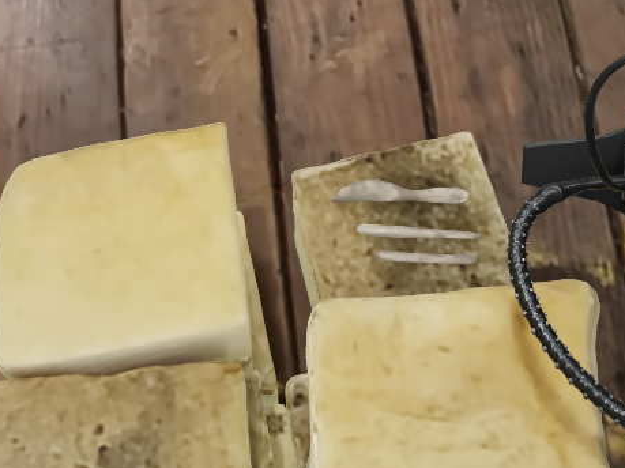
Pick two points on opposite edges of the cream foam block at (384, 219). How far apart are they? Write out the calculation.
Physical size ≈ 10.3 cm
Edges: (295, 229), (499, 207)
Apparent size = √((499 - 295)² + (229 - 207)²) = 205 px
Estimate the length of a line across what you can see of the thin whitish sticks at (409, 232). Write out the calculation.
Physical size ≈ 6.1 cm
Edges: (356, 229), (480, 236)
Apparent size = √((480 - 356)² + (236 - 229)²) = 124 px
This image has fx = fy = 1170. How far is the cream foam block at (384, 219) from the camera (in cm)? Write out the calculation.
Depth = focal length · physical size / apparent size = 1170 · 10.3 / 205 = 58.8 cm
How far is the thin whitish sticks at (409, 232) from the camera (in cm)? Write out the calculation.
Depth = focal length · physical size / apparent size = 1170 · 6.1 / 124 = 57.6 cm
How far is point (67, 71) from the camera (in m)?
0.765
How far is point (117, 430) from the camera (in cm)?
51.8
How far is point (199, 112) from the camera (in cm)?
74.2
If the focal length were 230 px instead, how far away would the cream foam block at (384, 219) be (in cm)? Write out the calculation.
Depth = focal length · physical size / apparent size = 230 · 10.3 / 205 = 11.6 cm
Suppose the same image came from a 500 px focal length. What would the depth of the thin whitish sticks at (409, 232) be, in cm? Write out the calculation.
Depth = focal length · physical size / apparent size = 500 · 6.1 / 124 = 24.6 cm
